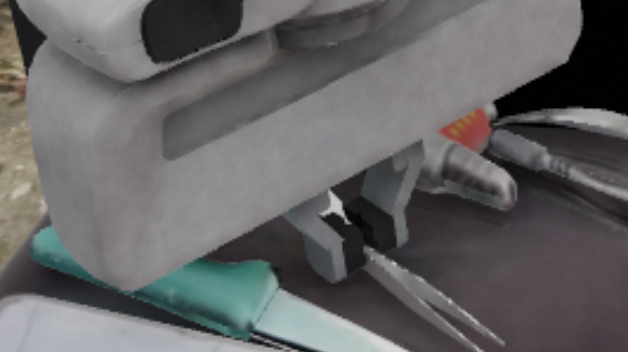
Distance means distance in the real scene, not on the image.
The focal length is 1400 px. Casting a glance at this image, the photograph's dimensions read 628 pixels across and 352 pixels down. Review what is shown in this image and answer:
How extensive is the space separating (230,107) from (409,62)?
0.07m

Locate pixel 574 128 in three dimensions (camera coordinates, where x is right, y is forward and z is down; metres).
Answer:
(0.107, 0.572, -0.019)

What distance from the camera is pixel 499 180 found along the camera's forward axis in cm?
52.6

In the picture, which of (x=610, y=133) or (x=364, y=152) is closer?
(x=364, y=152)

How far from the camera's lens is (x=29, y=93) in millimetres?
427

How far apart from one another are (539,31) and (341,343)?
130 millimetres

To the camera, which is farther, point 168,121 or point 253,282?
point 253,282

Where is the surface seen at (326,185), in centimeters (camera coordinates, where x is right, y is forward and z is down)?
(0.4, 46.3, 0.3)

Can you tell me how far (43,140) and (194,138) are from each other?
45mm

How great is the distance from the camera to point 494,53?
483 millimetres

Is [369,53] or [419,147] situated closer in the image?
[369,53]

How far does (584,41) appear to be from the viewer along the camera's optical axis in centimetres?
55.0

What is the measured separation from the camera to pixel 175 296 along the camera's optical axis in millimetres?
494

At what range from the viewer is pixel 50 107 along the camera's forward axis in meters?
0.41

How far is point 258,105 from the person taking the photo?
0.43m

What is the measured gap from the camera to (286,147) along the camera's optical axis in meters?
0.45

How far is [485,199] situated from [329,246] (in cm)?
7.6
